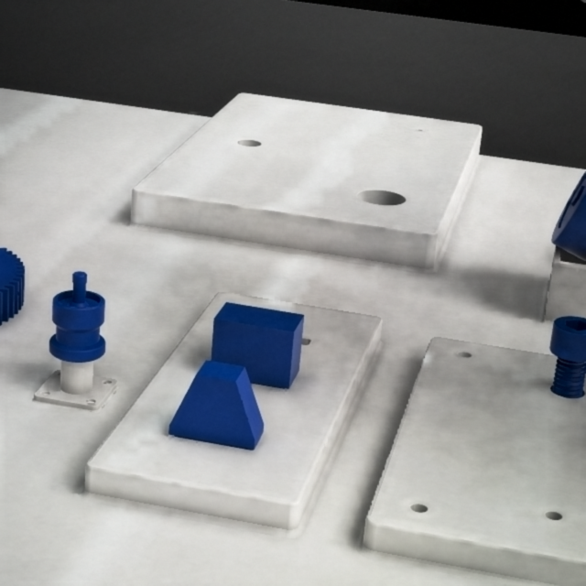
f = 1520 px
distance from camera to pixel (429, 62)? About 0.829 m.
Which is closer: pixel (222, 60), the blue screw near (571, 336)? The blue screw near (571, 336).
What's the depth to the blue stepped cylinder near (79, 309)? About 0.381 m.
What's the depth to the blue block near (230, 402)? About 0.353 m.
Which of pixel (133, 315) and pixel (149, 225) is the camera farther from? Pixel (149, 225).
